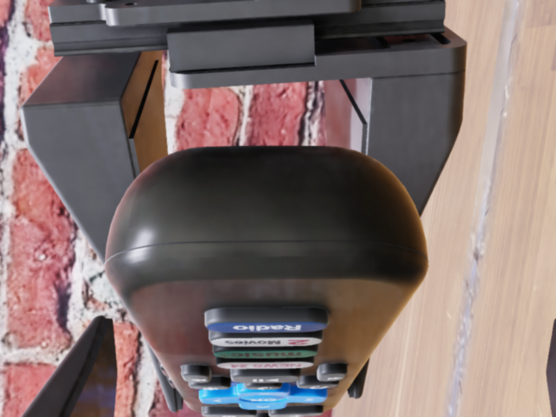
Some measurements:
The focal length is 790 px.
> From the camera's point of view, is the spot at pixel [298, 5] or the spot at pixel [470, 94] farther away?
spot at pixel [470, 94]
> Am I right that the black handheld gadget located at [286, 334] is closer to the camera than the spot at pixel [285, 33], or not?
yes
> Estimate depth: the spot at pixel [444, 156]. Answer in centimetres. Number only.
16.6
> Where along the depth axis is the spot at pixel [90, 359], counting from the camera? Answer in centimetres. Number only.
11.7
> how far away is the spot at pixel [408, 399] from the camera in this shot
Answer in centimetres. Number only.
60.6
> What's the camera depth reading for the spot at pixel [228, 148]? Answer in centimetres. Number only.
9.8
